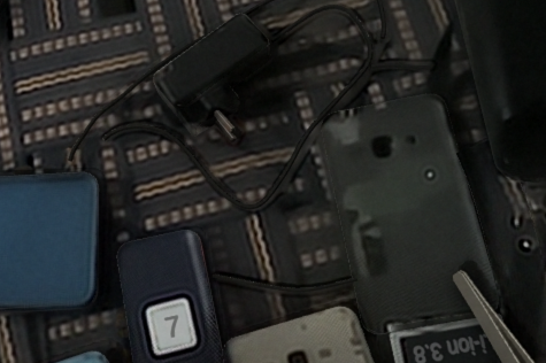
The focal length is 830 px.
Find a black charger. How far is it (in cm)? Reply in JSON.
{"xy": [200, 74], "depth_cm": 45.8}
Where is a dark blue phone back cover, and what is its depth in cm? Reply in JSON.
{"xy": [169, 283], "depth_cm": 43.0}
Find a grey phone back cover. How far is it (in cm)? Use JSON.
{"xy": [421, 206], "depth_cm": 43.2}
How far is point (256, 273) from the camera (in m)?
0.435
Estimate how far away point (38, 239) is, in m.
0.441
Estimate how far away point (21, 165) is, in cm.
46.8
